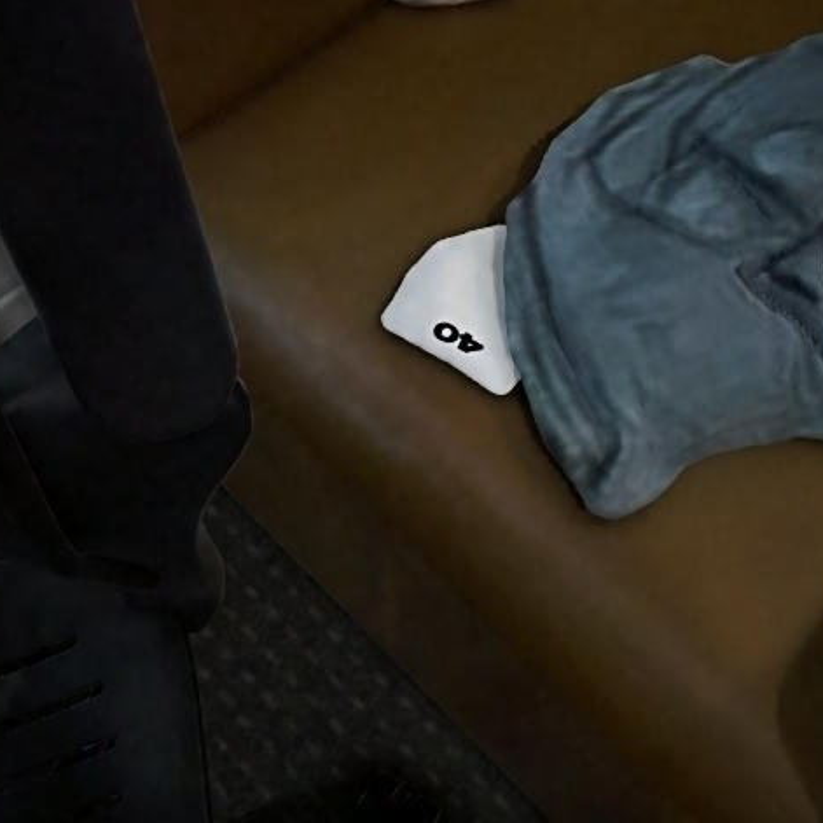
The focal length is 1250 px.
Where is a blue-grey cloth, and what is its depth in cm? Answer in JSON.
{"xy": [645, 306], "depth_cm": 59.9}
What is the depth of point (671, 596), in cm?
60.5
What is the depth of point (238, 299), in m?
0.690
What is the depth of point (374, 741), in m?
1.010
